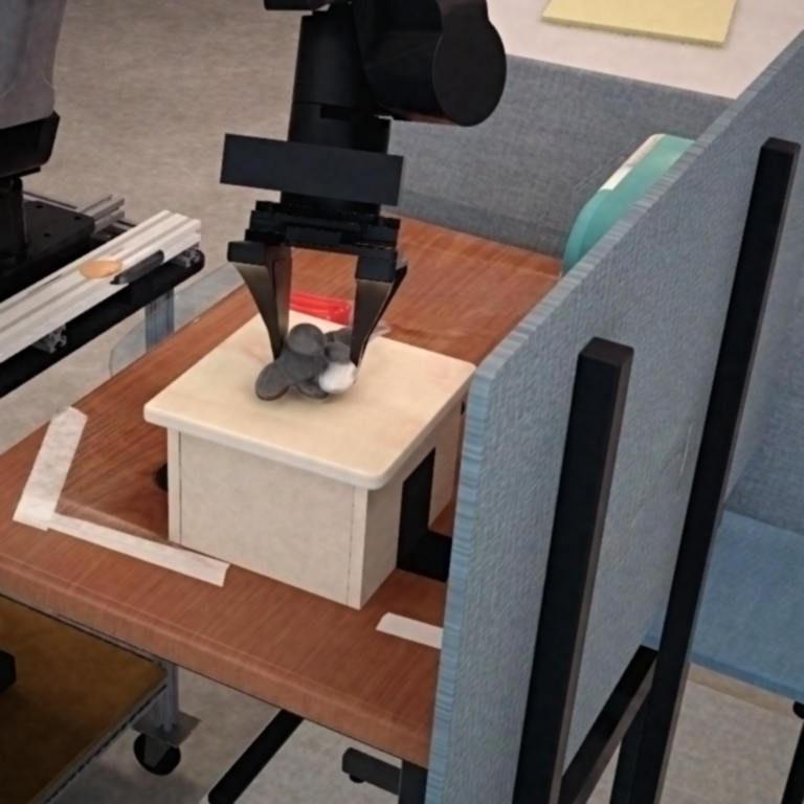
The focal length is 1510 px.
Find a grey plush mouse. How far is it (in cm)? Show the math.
Pixel: (319, 376)
Endpoints: (302, 322), (308, 398)
Size in the image = √((308 − 302)² + (398 − 322)²) = 76 px
True size ≈ 4.5 cm
Distance from the camera = focal length × true size / size in the image = 1510 × 4.5 / 76 = 89.4 cm
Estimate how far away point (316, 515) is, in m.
0.88
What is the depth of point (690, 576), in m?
1.10
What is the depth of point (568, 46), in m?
1.68
